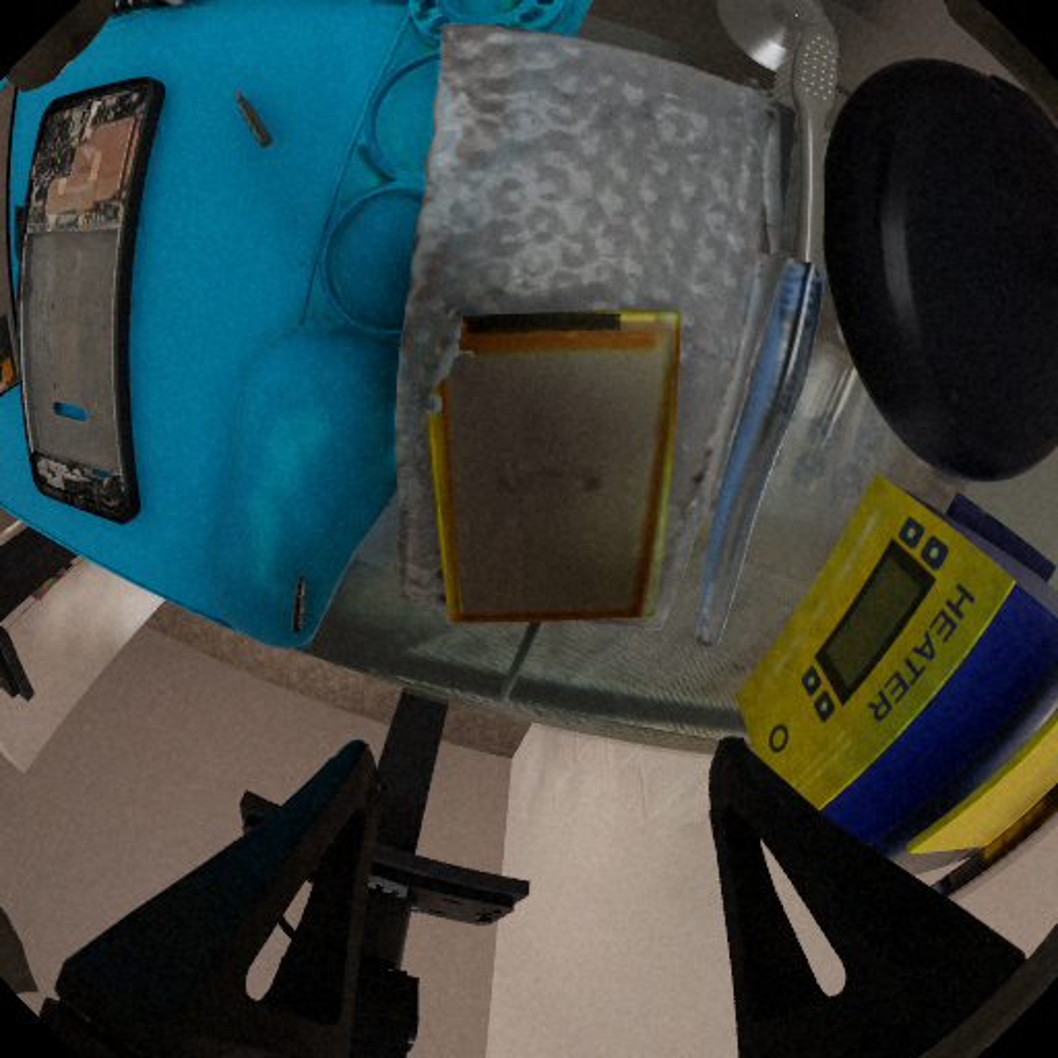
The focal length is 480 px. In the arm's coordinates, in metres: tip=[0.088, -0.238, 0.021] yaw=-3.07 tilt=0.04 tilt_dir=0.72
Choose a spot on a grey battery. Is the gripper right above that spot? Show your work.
Grey battery: pixel (561, 401)
Where the gripper would land: (548, 602)
Error right in the picture ≈ 0.002 m
Error up in the picture ≈ 0.061 m
Picture right, in the arm's axes = (cos(yaw), sin(yaw)) = (cos(-3.07), sin(-3.07)) = (-0.997, -0.072)
Picture up, in the arm's axes = (-sin(yaw), cos(yaw)) = (0.072, -0.997)
Move = error right * picture right + error up * picture up = 0.002 * (-0.997, -0.072) + 0.061 * (0.072, -0.997) = (0.002, -0.061) m
Goal = tip + move = (0.088, -0.238) + (0.002, -0.061) = (0.090, -0.299) m
Length of the move = sqrt(0.002^2 + (-0.061)^2) = 0.061 m
Lined up (within 0.02 m)? 0.061 >= 0.02, so no
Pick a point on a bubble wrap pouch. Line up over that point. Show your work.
Bubble wrap pouch: pixel (546, 215)
Where the gripper would land: (548, 602)
Error right in the picture ≈ 0.000 m
Error up in the picture ≈ 0.107 m
Picture right, in the arm's axes = (cos(yaw), sin(yaw)) = (cos(-3.07), sin(-3.07)) = (-0.997, -0.072)
Picture up, in the arm's axes = (-sin(yaw), cos(yaw)) = (0.072, -0.997)
Move = error right * picture right + error up * picture up = 0.000 * (-0.997, -0.072) + 0.107 * (0.072, -0.997) = (0.008, -0.107) m
Goal = tip + move = (0.088, -0.238) + (0.008, -0.107) = (0.096, -0.345) m
Length of the move = sqrt(0.008^2 + (-0.107)^2) = 0.107 m
Already lined up (within 0.02 m)? 0.107 >= 0.02, so no
